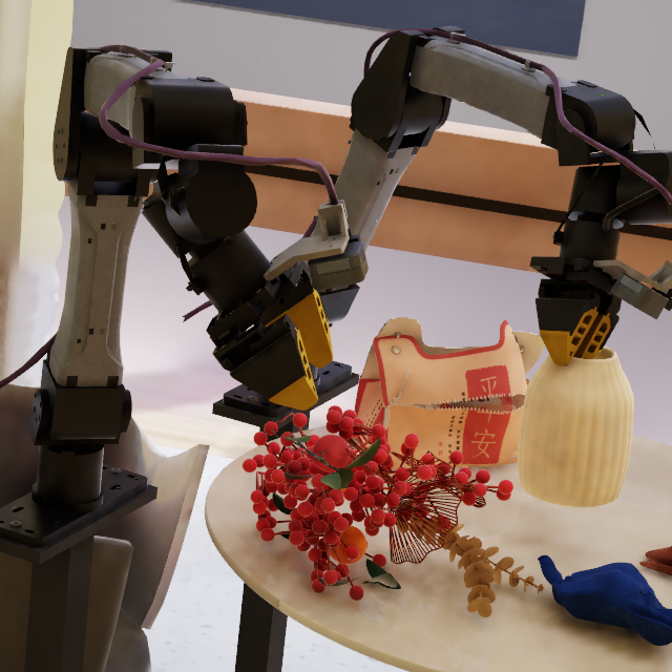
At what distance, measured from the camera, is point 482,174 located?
265.8 cm

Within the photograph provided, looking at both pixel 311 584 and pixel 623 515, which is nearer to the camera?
pixel 311 584

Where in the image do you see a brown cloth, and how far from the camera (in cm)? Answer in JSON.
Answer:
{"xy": [662, 560], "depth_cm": 225.5}

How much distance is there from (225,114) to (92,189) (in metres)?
0.27

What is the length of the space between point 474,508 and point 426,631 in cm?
31.2

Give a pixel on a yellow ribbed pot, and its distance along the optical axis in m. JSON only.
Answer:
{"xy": [588, 419], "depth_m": 2.209}

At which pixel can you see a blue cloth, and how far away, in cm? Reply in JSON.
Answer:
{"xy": [630, 593], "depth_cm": 205.8}

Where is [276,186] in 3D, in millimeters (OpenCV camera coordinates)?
(-71, -180, 2713)

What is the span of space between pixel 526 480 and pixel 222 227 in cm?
65.8

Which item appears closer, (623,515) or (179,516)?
(623,515)

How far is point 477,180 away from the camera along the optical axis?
8.729 feet

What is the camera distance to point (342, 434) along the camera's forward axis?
207.7cm

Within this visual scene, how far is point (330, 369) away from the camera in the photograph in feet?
8.69

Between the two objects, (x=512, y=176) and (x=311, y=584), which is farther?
(x=512, y=176)

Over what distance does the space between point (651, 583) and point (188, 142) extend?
725 millimetres

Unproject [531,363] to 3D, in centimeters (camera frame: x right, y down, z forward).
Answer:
(21.8, 3.1, 250.8)

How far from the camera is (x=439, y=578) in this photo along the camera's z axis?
2.17 meters

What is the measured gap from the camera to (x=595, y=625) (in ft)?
6.92

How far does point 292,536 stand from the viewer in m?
2.07

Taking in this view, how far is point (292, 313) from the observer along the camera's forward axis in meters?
1.86
